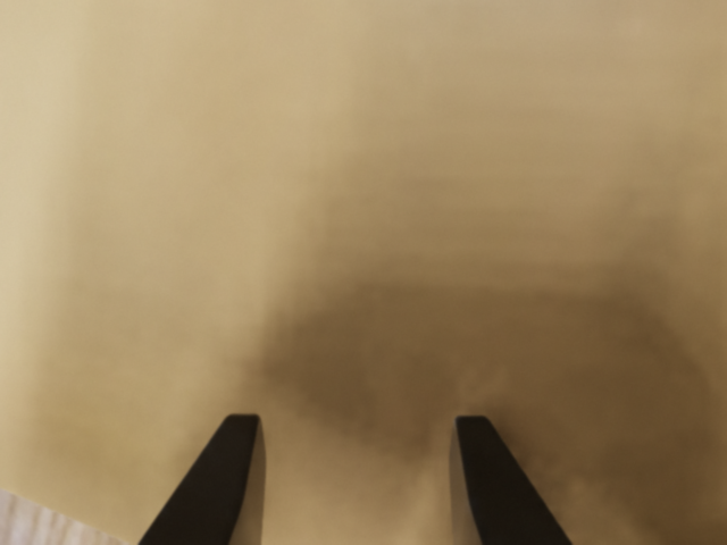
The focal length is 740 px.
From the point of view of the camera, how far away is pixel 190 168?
0.126 m

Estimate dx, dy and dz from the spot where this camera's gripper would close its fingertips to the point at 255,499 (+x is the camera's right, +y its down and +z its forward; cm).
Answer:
(-1.2, 0.5, -0.9)

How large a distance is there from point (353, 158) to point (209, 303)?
0.036 m

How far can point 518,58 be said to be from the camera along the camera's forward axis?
0.104 m

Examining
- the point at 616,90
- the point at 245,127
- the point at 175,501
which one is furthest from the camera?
the point at 245,127

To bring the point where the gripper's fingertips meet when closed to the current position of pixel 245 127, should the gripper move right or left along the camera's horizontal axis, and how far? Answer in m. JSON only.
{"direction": "left", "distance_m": 0.018}

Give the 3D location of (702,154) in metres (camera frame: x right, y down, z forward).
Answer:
(0.044, -0.015, 0.097)

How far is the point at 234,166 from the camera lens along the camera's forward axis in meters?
0.123

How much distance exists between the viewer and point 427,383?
0.115 meters

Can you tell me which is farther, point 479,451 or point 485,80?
point 485,80

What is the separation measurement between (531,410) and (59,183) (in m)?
0.092

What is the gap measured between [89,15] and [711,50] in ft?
0.327

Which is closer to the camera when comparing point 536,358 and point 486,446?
point 486,446

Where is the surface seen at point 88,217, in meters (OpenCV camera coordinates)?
(-0.050, -0.010, 0.135)

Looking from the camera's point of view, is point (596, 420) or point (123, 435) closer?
point (596, 420)

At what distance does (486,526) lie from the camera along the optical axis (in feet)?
0.247

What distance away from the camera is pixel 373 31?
0.111 metres

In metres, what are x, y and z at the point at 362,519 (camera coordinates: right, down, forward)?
(0.000, 0.041, 0.122)

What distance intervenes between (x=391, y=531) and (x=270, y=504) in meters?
0.022

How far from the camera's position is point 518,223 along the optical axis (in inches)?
4.20

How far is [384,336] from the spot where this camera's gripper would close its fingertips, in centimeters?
2.4

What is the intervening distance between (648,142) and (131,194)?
8.5cm

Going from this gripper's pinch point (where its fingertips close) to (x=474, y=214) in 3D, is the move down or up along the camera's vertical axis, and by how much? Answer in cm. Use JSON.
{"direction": "up", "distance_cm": 3.0}

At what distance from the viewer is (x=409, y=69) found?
0.110 meters

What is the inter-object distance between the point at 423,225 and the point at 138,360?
0.196 ft

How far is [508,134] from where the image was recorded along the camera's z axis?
0.346 feet

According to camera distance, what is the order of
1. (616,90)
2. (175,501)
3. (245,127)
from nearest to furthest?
(175,501), (616,90), (245,127)
